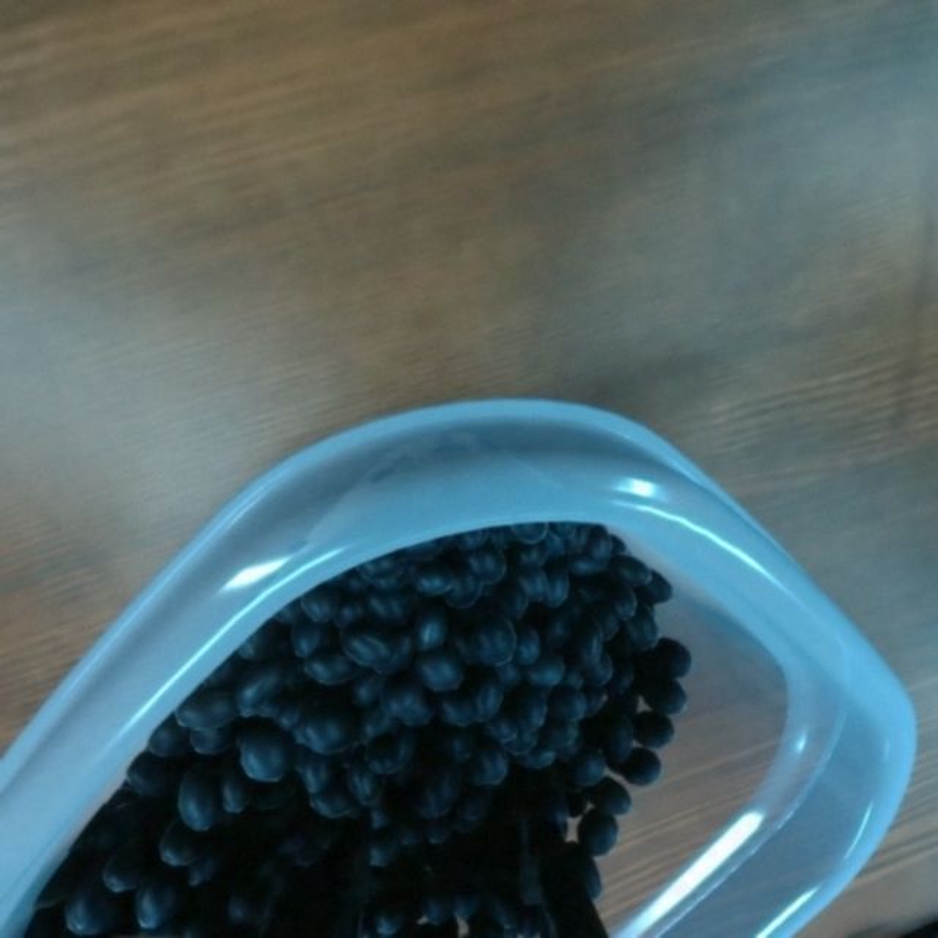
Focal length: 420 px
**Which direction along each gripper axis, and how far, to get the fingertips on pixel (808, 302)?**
Right: 10cm; up: 11cm; forward: 6cm.

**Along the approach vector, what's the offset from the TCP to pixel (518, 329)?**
5cm.

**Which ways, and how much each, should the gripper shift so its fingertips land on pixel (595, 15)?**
Right: 3cm; up: 17cm; forward: 5cm.

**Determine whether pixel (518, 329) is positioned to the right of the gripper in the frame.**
Yes.

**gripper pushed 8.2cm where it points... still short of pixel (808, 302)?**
No.

